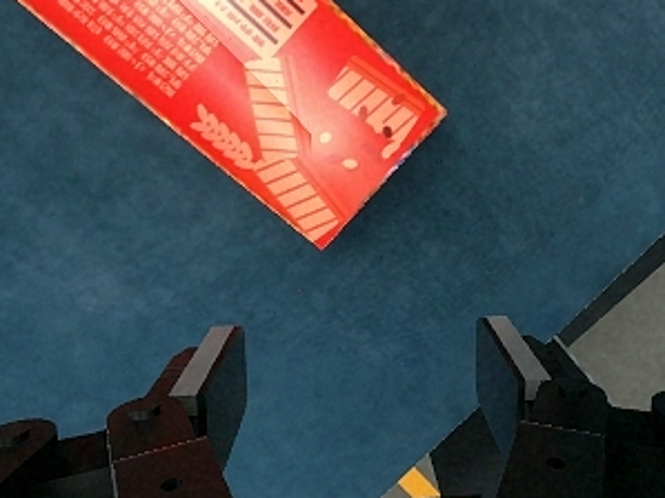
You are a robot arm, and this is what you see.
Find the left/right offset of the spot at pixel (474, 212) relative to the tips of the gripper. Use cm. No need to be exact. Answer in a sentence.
I'd say 7 centimetres right.

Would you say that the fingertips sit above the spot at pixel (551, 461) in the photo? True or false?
True.

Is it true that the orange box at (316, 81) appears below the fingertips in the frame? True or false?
False.

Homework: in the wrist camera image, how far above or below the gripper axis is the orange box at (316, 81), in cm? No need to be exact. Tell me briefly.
Should be 7 centimetres up.

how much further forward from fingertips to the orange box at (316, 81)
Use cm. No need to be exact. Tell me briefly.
The orange box at (316, 81): 13 centimetres.

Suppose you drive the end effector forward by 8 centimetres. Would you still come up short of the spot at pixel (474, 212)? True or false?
true

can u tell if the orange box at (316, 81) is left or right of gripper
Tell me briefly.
From what I can see, left.

